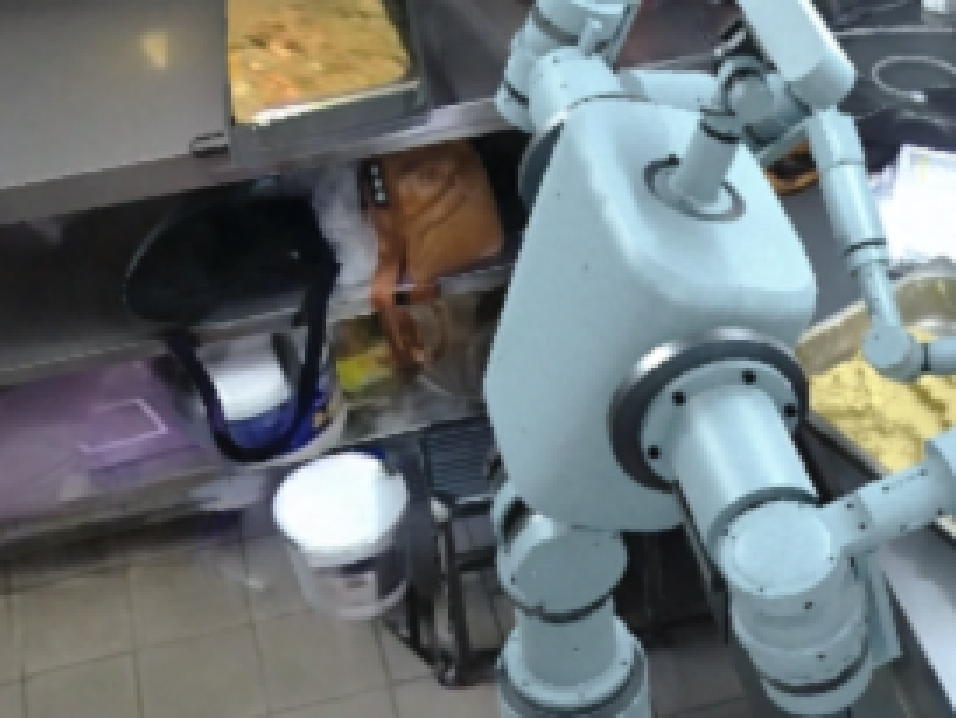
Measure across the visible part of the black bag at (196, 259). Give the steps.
Physical size ≈ 32.2 cm
Edges: (126, 273), (325, 236)
Apparent size = √((325 − 126)² + (273 − 236)²) = 202 px
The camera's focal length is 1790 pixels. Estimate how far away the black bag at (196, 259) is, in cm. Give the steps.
Depth = focal length × physical size / apparent size = 1790 × 32.2 / 202 = 285.3 cm
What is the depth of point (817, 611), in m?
1.250
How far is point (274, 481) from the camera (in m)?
3.361
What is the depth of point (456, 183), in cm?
291.1
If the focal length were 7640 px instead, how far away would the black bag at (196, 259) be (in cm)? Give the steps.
Depth = focal length × physical size / apparent size = 7640 × 32.2 / 202 = 1217.9 cm
